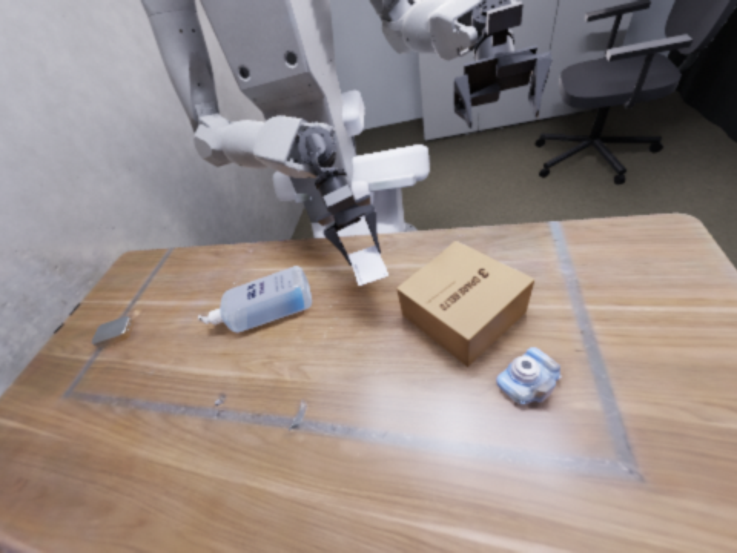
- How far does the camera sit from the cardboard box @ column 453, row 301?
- The distance between the lens and the cardboard box @ column 453, row 301 is 531 millimetres.
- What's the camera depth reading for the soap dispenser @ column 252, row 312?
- The soap dispenser @ column 252, row 312 has a depth from the camera of 634 millimetres.
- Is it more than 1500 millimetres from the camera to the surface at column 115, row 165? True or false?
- False
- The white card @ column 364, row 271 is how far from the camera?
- The white card @ column 364, row 271 sits 572 millimetres from the camera.
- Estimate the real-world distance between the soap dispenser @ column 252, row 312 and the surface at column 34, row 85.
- The distance from the soap dispenser @ column 252, row 312 to the surface at column 34, row 85 is 924 millimetres.
